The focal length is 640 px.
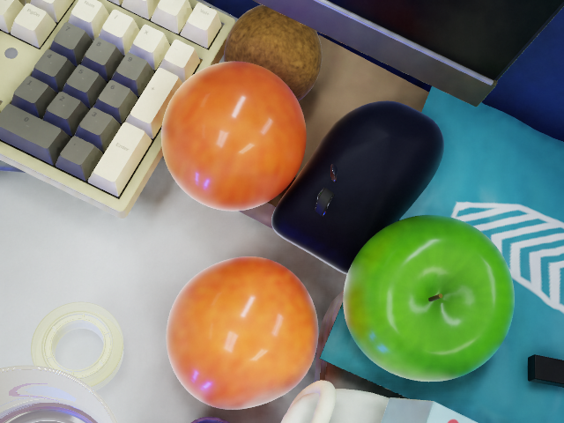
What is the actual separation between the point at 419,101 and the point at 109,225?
21.3 centimetres

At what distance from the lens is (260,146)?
307mm

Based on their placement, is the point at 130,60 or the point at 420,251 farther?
the point at 130,60

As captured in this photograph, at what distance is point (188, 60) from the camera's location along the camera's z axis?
0.356 m

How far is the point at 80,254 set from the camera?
0.365 metres

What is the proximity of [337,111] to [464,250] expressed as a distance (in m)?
0.151

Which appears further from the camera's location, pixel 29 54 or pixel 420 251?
pixel 29 54

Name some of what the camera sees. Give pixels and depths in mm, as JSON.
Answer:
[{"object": "orange fruit", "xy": [234, 337], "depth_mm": 289}, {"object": "green apple", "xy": [415, 269], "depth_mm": 287}, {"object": "transparent tape", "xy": [96, 374], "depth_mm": 323}]

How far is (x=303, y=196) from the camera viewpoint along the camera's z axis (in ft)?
1.111

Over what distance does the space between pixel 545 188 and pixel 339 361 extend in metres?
0.161

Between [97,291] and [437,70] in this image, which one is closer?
[437,70]

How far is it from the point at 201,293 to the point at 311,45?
0.509 ft

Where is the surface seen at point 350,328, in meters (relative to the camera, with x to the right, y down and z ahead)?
(0.033, 0.056, 0.307)

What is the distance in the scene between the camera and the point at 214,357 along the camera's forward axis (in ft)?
0.951

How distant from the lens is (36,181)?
0.377 metres

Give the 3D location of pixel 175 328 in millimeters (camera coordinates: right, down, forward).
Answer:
(-50, 55, 304)

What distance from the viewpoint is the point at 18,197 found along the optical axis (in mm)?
371

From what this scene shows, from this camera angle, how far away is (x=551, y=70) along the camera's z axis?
0.383 meters
